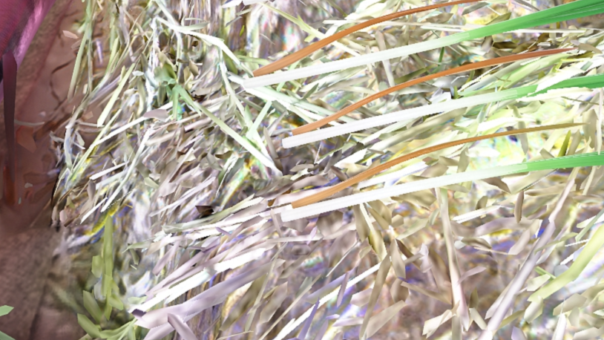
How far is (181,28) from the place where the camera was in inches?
22.82

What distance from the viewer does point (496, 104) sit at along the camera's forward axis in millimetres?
393

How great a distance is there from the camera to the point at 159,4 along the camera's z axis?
0.63m

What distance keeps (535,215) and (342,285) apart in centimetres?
16.8

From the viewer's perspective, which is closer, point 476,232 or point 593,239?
point 593,239

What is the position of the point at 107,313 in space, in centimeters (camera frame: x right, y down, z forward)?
(-23.1, 17.1, 54.4)

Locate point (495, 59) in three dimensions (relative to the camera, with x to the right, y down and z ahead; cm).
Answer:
(17.0, -9.7, 38.4)

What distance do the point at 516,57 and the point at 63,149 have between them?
0.53 meters

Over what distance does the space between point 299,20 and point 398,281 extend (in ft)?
0.95

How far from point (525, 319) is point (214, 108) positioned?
1.251 feet

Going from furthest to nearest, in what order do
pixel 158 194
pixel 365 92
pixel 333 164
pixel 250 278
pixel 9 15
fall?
pixel 9 15, pixel 158 194, pixel 365 92, pixel 333 164, pixel 250 278

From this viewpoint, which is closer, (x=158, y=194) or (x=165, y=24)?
(x=158, y=194)

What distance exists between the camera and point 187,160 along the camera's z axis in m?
0.50

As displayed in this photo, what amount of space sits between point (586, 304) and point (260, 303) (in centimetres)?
25.3

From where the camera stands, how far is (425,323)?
348mm

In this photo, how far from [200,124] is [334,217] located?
22.5 cm

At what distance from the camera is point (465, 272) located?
0.35 metres

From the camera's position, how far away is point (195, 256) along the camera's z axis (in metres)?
0.42

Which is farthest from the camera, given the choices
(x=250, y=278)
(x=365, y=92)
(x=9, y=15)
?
(x=9, y=15)

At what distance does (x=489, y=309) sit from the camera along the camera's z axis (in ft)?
1.12

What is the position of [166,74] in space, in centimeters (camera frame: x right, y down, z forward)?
(-17.1, -12.1, 58.0)

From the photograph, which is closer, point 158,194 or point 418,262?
point 418,262

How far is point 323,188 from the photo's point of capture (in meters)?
0.41
